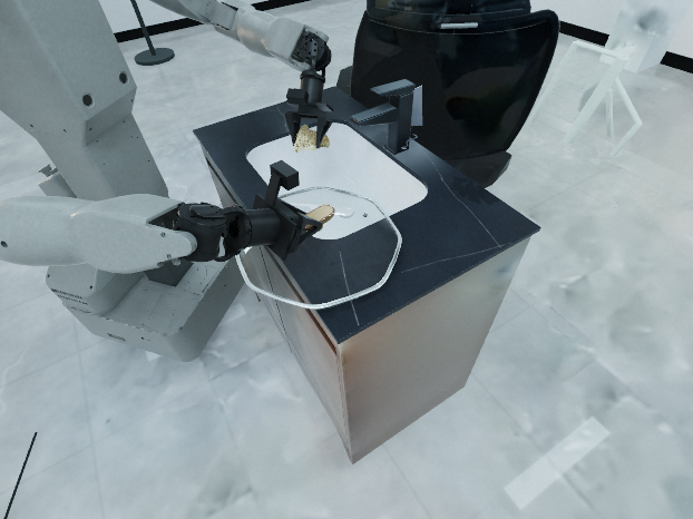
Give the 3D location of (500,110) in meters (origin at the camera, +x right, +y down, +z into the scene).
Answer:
(0.503, -0.485, 1.244)

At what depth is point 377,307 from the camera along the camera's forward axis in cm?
65.6

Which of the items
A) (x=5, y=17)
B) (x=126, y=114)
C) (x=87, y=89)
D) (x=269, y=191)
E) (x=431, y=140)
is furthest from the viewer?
(x=431, y=140)

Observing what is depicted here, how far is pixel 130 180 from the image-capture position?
1.082m

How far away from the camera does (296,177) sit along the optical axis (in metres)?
0.564

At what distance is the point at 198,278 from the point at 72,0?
0.874m

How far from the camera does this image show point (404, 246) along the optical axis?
2.463ft

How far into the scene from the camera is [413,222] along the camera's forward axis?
2.615 ft

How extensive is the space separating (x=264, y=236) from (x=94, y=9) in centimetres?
70.6

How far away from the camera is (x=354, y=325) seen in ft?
2.080

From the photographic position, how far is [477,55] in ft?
3.310

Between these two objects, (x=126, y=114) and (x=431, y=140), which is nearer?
(x=126, y=114)

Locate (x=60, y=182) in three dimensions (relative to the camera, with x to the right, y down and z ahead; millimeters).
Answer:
(-884, -240, 1174)

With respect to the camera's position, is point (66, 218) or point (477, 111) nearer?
point (66, 218)

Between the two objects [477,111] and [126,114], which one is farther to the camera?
[477,111]

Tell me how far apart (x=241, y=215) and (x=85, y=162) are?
0.693 m

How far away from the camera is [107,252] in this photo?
1.663 ft

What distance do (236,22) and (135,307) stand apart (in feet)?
3.207

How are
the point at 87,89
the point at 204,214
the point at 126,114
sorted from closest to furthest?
1. the point at 204,214
2. the point at 87,89
3. the point at 126,114

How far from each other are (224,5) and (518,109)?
97.1 centimetres

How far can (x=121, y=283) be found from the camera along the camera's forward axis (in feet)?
4.395

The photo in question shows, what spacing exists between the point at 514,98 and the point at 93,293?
4.895ft

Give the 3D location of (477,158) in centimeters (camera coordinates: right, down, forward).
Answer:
(48.9, -37.7, 142.7)
